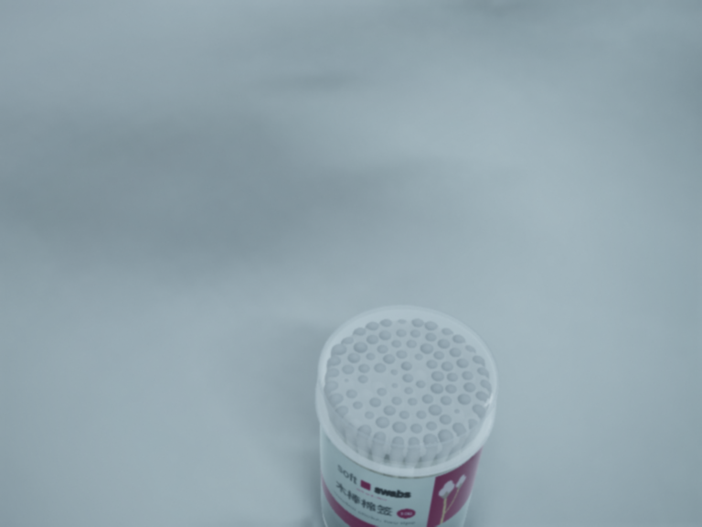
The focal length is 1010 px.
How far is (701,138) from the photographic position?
532 mm

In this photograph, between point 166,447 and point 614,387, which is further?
point 614,387

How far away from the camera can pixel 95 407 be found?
0.397 metres

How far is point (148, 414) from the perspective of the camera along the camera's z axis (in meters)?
0.396

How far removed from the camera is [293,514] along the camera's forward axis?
36.7 cm

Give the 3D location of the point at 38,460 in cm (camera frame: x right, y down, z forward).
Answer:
(-11.7, 7.4, 37.9)

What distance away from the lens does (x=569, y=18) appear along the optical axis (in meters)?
0.612

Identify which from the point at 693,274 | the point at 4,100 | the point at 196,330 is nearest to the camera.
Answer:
the point at 196,330

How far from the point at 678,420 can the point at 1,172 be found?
1.089 ft

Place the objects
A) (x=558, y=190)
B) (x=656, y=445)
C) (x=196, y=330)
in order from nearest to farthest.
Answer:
(x=656, y=445), (x=196, y=330), (x=558, y=190)

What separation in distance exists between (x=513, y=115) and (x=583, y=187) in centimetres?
6.4

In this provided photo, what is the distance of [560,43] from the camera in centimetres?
59.2

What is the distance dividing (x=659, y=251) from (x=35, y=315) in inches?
11.07

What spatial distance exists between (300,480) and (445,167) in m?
0.196

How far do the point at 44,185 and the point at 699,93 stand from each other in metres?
0.353

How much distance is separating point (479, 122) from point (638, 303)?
0.141 meters

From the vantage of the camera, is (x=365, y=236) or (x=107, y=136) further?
(x=107, y=136)

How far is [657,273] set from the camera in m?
0.460

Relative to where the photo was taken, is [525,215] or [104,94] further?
[104,94]

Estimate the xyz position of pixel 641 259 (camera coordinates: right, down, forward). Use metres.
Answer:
(0.133, -0.002, 0.466)

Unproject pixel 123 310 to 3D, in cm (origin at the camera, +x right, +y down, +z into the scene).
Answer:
(-9.7, 2.0, 43.4)

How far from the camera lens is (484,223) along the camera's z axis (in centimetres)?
48.0

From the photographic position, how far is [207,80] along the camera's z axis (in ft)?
1.819
